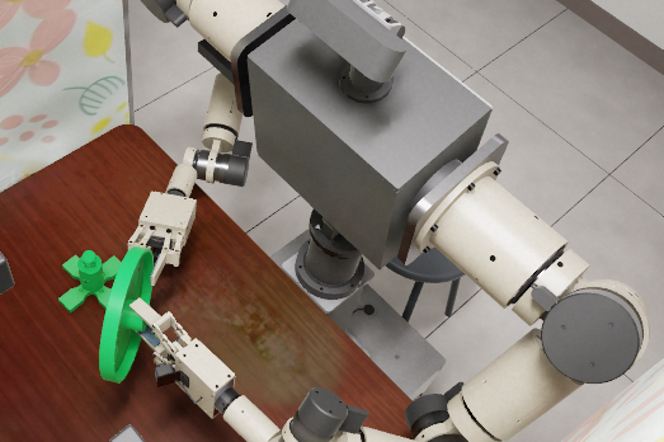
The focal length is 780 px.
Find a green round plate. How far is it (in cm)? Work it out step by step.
Position in the image: (122, 296)
Endpoints: (112, 380), (141, 247)
Apparent span = sqrt((141 - 112)^2 + (380 - 247)^2) = 136 px
True span ≈ 19.5 cm
Distance from the camera = focal length * true span / apparent span = 780 * 19.5 / 136 = 111.8 cm
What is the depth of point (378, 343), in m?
1.926
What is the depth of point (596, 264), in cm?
248.6
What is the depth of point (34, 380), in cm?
133.5
